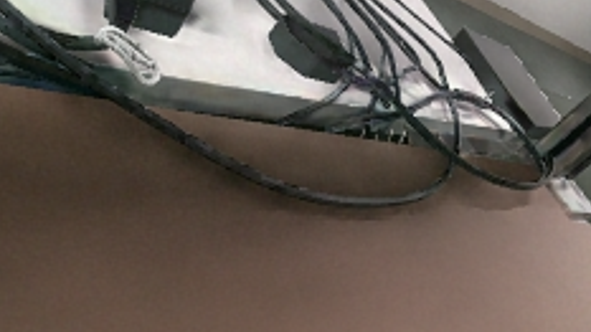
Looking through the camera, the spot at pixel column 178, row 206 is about 262 millimetres away.
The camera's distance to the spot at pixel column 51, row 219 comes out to 228 millimetres.
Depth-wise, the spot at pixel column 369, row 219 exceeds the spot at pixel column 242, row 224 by 53 millimetres.
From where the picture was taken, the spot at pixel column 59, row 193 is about 237 millimetres away.
